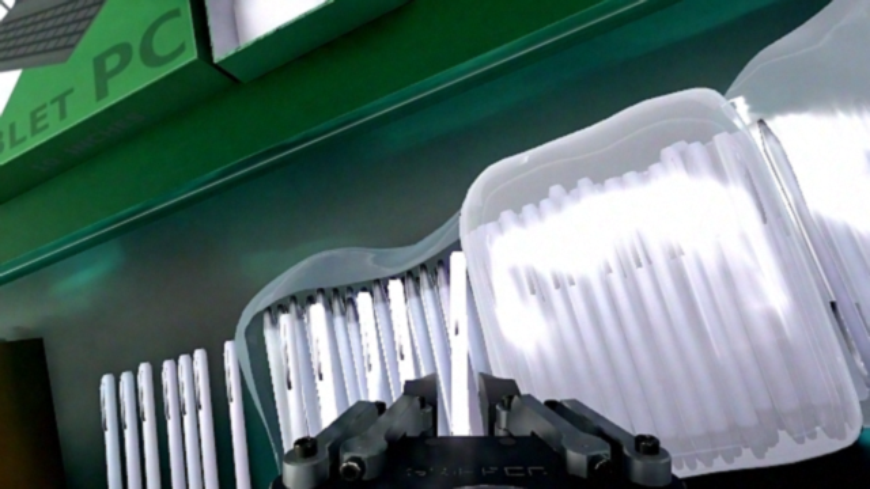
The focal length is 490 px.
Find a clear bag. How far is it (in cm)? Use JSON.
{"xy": [619, 213], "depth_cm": 19.3}
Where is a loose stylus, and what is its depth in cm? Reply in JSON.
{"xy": [132, 484], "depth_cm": 33.8}
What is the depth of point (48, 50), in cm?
37.7
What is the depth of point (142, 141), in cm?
37.8
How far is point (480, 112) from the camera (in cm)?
28.4
